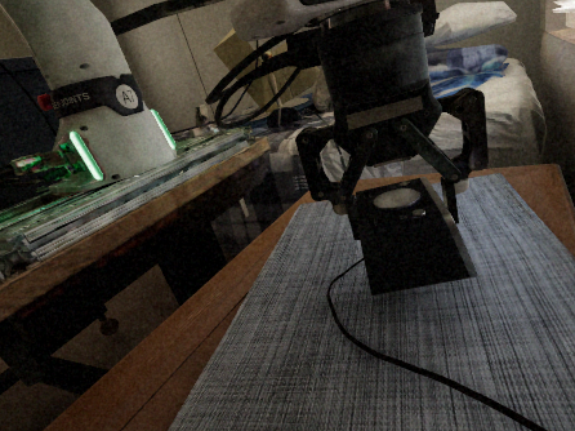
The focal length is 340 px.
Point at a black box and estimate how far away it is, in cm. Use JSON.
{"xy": [423, 252], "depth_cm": 25.5}
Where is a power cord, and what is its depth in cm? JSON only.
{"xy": [457, 386], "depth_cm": 20.3}
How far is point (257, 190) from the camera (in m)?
1.06
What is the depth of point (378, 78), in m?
0.22
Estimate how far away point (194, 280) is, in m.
0.58
